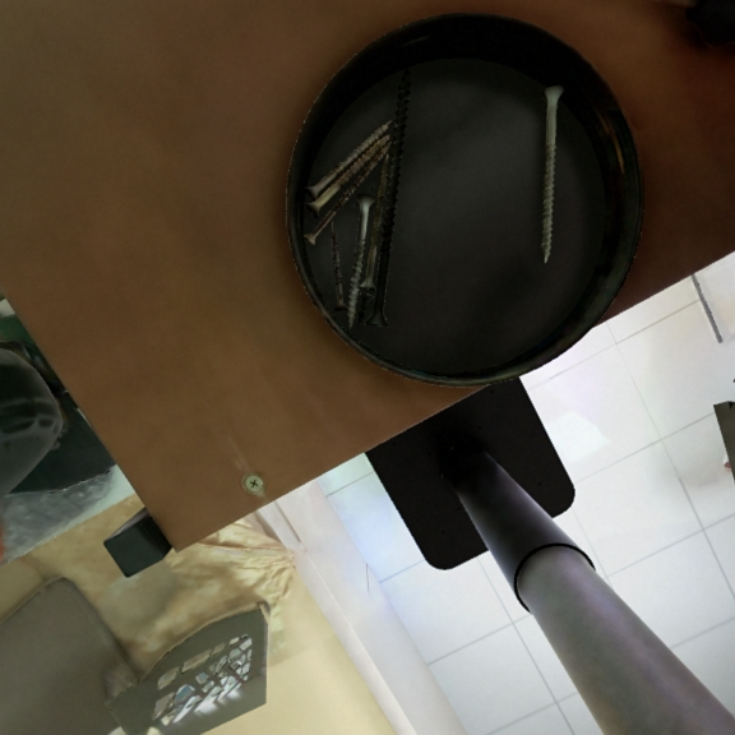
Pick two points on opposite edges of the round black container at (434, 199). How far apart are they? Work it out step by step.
Actual size ≈ 12.5 cm
Edges: (286, 199), (644, 199)
Apparent size = 644 − 286 = 358 px
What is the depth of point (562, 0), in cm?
13.1
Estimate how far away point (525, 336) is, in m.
0.142
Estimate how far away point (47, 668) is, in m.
0.919
